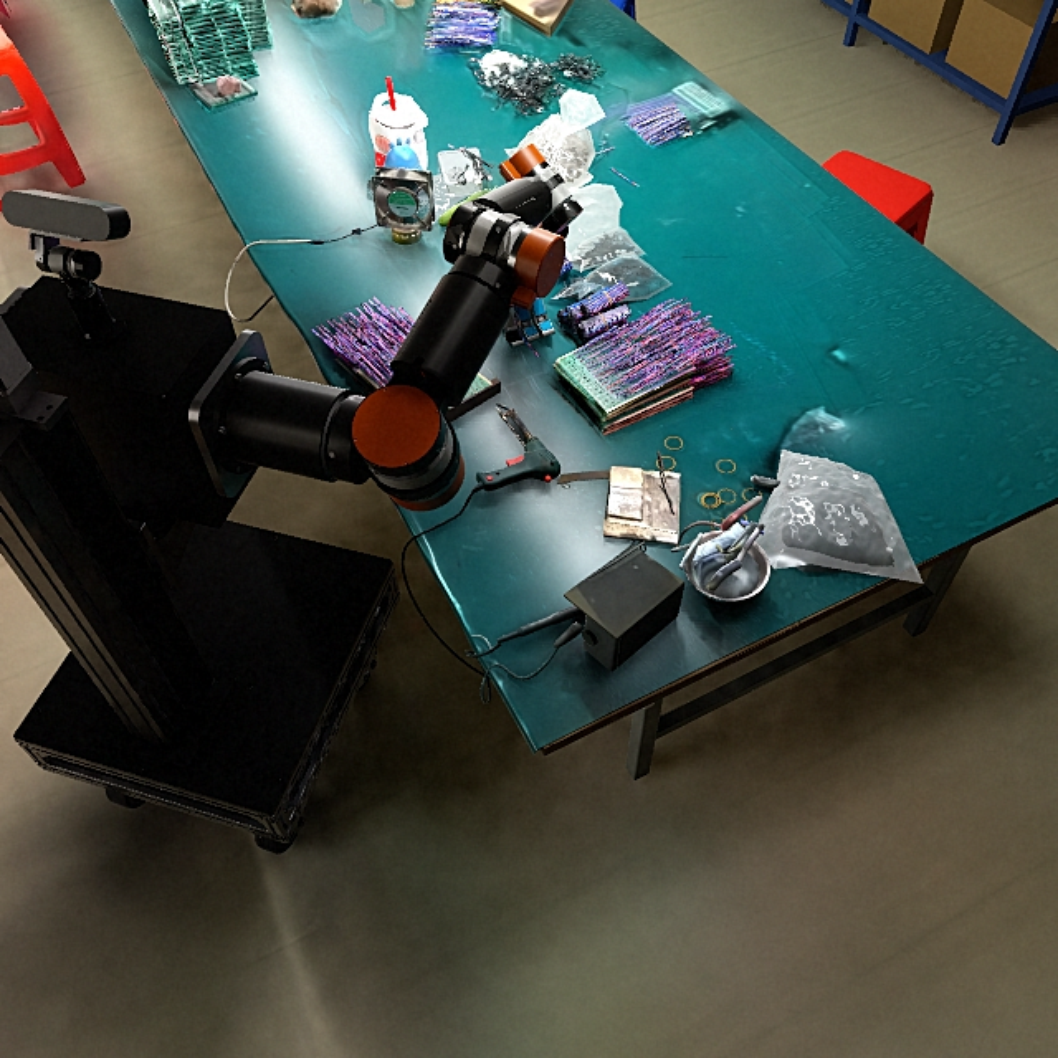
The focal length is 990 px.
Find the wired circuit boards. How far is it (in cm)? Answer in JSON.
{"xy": [638, 366], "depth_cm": 179.7}
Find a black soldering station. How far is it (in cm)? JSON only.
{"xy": [633, 590], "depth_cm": 143.4}
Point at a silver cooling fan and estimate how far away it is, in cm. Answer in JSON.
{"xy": [392, 195], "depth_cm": 203.9}
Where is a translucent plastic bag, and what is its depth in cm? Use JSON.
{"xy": [824, 533], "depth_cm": 153.6}
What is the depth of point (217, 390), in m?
1.34
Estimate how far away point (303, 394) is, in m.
1.36
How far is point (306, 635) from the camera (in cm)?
190.4
